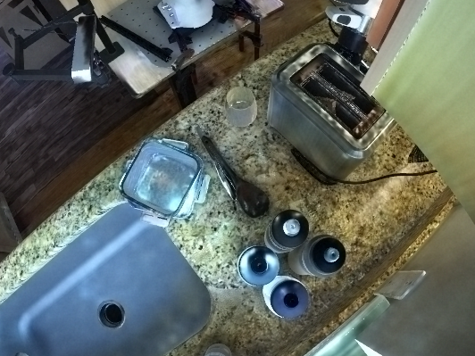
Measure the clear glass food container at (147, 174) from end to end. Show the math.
Actual span ≈ 16.0 cm
Edges: (144, 207), (175, 146)
Span in the image = √((175 - 144)² + (207 - 146)²) = 68 px
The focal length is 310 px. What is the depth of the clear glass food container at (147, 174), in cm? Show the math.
Distance from the camera = focal length × actual span / span in the image = 310 × 16.0 / 68 = 72.9 cm
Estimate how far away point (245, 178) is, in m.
0.76
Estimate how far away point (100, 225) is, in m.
0.88
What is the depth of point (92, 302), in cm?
96.5
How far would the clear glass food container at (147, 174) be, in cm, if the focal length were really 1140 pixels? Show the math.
Distance from the camera = focal length × actual span / span in the image = 1140 × 16.0 / 68 = 268.2 cm
